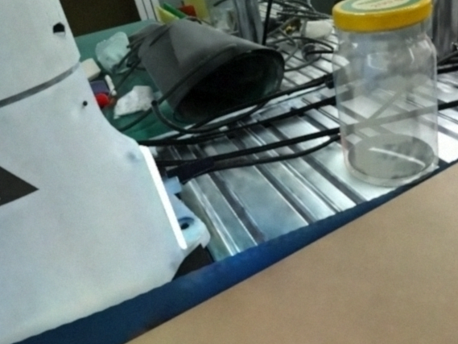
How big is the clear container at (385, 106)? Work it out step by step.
Actual size ≈ 11.3 cm
Opposite edges: (383, 32), (386, 185)
Size in the image = √((386 - 383)² + (185 - 32)²) = 153 px
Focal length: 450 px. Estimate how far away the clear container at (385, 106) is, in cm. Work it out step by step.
Depth = focal length × actual size / size in the image = 450 × 11.3 / 153 = 33.2 cm
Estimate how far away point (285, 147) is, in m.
0.432
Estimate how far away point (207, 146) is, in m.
0.463
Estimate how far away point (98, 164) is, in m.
0.246
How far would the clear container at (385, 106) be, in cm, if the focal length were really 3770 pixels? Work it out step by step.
Depth = focal length × actual size / size in the image = 3770 × 11.3 / 153 = 278.4 cm
